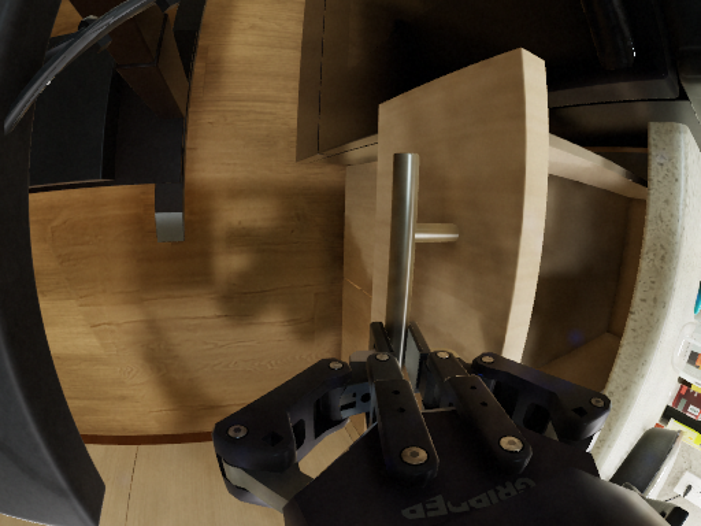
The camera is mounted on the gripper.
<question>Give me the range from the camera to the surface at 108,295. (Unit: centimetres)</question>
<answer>The surface at 108,295 sits 73.6 cm from the camera.</answer>
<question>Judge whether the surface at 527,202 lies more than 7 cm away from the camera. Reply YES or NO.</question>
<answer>YES.</answer>
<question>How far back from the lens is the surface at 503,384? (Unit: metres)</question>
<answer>The range from the camera to the surface at 503,384 is 0.116 m.</answer>
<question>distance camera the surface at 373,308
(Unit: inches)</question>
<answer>The estimated depth of the surface at 373,308 from the camera is 10.0 in.</answer>
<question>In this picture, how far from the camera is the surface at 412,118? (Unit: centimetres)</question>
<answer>In camera coordinates, the surface at 412,118 has a depth of 18.3 cm.</answer>
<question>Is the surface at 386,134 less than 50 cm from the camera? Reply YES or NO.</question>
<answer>YES.</answer>
